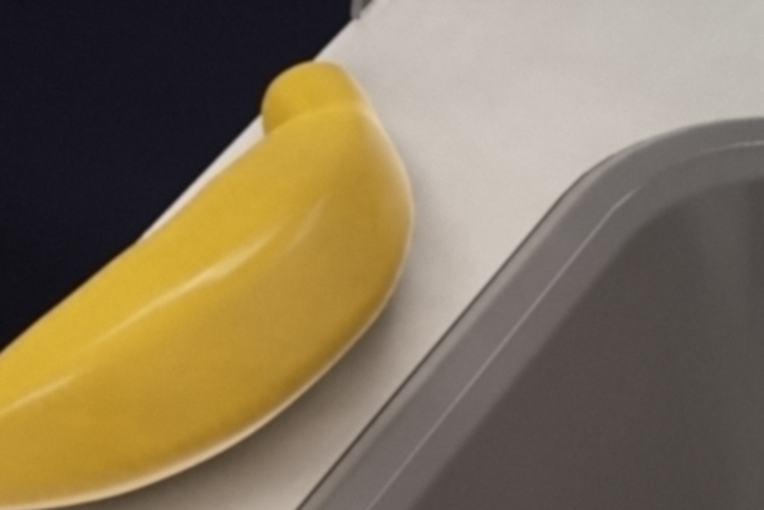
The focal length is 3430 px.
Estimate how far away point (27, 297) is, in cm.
131.1
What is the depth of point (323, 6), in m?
1.447
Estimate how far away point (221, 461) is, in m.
0.512
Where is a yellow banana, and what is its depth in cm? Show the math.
Position in the image: (310, 260)
Opposite edges: (114, 260), (269, 419)
Span in the image = √((269 - 114)² + (419 - 260)²) = 222 px
Physical span ≈ 3.3 cm
Depth = focal length · physical span / span in the image = 3430 · 3.3 / 222 = 51.0 cm
